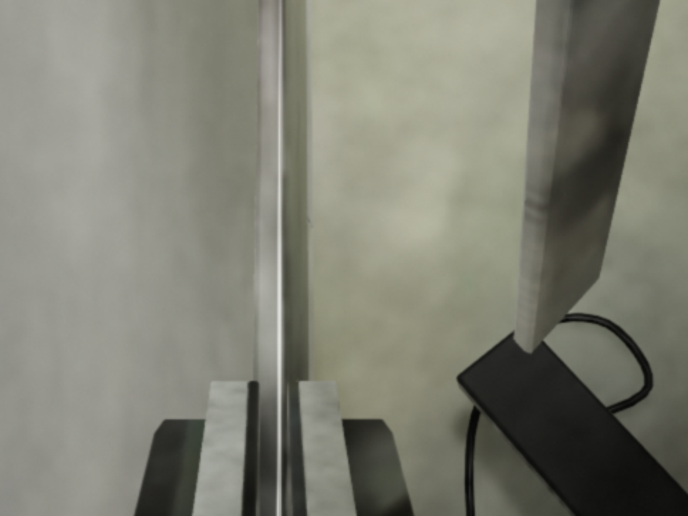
Query: For this image, is the camera closer to the point at (219,401) or not, when compared with the point at (442,240)? Return a boolean.
Result: true
Query: Tell which is farther away: the point at (249,299) or the point at (272,273).
Result: the point at (249,299)
Query: Give the depth of the point at (350,286) relative to the camera. No need to be exact.
Result: about 104 cm
Query: Say the depth of the point at (448,492). No need to be exact.
Result: about 94 cm
Query: distance from camera to the point at (629,259)? No need to be exact.
Result: about 100 cm
Query: Checking: how far is the point at (350,286) from the point at (249,299)? No need to be exact.
Result: about 80 cm
